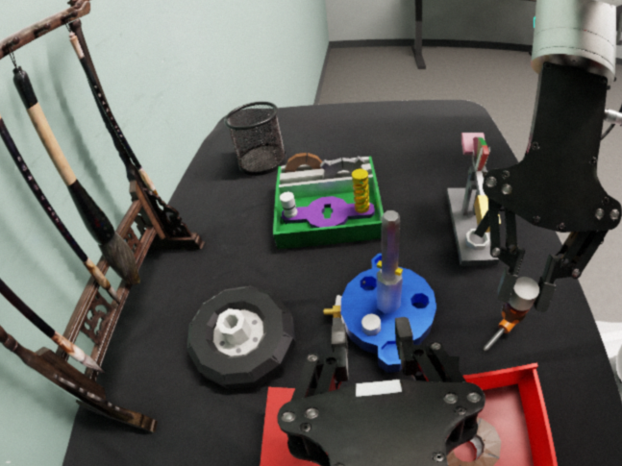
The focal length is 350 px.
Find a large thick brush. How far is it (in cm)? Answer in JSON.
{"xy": [125, 256], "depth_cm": 30.9}
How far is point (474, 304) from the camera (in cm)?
35.6
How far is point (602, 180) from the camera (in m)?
1.580
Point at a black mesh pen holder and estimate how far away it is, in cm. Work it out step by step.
Pixel: (264, 166)
Edge pixels: (233, 146), (279, 131)
Size in the image = sqrt((279 - 233)^2 + (146 - 131)^2) = 48 px
True size ≈ 8.0 cm
Depth = focal length * true size / size in the image = 350 * 8.0 / 48 = 58.3 cm
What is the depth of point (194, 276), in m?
0.413
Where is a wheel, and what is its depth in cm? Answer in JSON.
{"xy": [223, 338], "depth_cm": 32.3}
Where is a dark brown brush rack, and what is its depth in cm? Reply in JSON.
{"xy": [161, 231], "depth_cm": 41.9}
